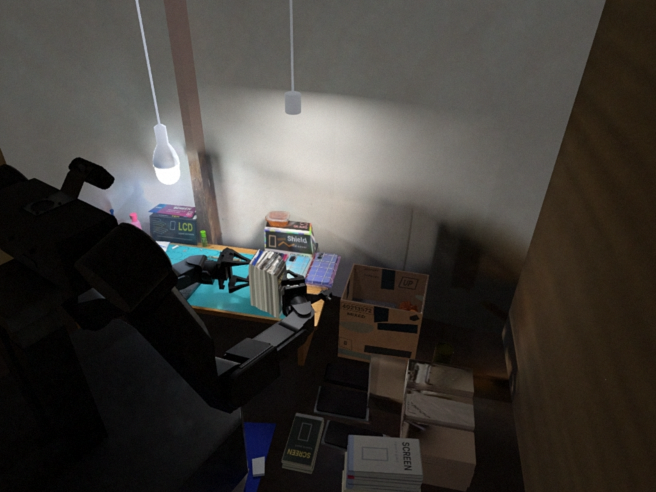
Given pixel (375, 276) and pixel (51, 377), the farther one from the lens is pixel (375, 276).
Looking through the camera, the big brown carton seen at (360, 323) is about 1.6 metres away.
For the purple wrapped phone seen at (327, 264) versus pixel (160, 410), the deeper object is the purple wrapped phone seen at (327, 264).
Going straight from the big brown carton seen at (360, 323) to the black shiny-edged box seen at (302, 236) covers 0.4 metres.
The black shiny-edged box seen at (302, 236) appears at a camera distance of 1.7 metres.
